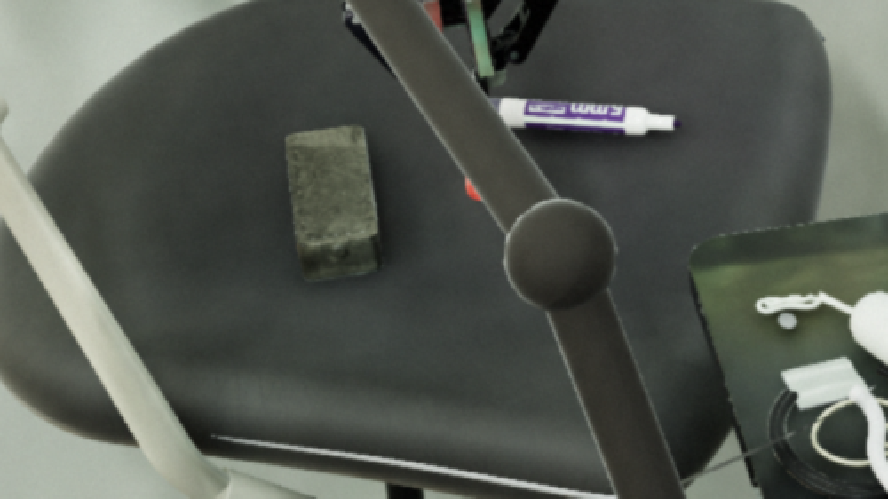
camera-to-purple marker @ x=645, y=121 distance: 2.22 metres
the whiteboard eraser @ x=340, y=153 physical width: 0.05 metres
